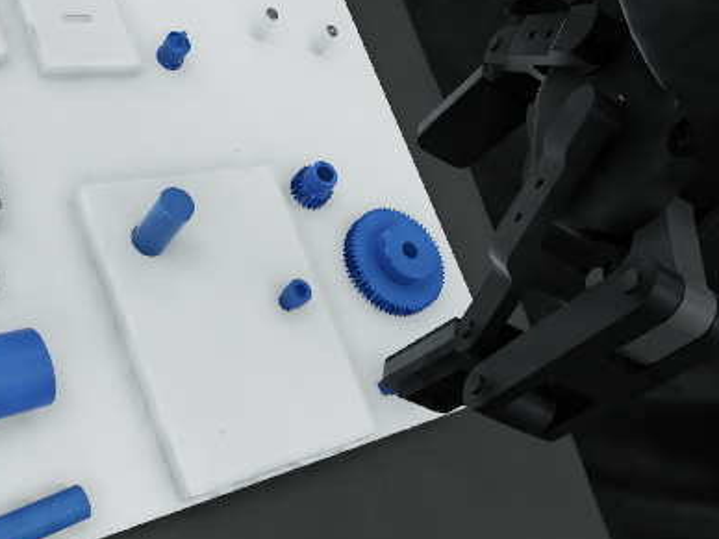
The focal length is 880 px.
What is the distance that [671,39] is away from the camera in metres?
0.171

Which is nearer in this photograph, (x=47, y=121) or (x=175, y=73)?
(x=47, y=121)

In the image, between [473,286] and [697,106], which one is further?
[473,286]

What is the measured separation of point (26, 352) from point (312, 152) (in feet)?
0.722

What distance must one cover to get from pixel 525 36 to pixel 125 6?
29.1 cm

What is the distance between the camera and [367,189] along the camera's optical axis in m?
0.515

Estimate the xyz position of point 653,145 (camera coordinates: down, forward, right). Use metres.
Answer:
(-0.026, 0.189, 0.061)

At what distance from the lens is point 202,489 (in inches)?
14.51

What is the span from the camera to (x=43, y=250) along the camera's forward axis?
391 millimetres

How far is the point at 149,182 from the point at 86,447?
0.427 feet

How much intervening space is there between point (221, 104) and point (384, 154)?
0.345 feet

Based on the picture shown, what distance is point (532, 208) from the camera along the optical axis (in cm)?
20.8

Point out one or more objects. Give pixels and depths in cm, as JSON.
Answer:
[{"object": "blue peg", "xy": [151, 232], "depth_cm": 38.9}, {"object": "large blue gear", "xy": [414, 271], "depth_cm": 47.9}]

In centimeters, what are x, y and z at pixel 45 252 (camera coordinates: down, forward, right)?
(-0.7, 39.2, -14.1)

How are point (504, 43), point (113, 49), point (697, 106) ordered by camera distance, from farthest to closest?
point (113, 49) > point (504, 43) > point (697, 106)

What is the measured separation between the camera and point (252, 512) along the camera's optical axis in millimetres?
398

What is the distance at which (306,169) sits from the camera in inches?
18.98

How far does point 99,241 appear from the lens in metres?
0.393
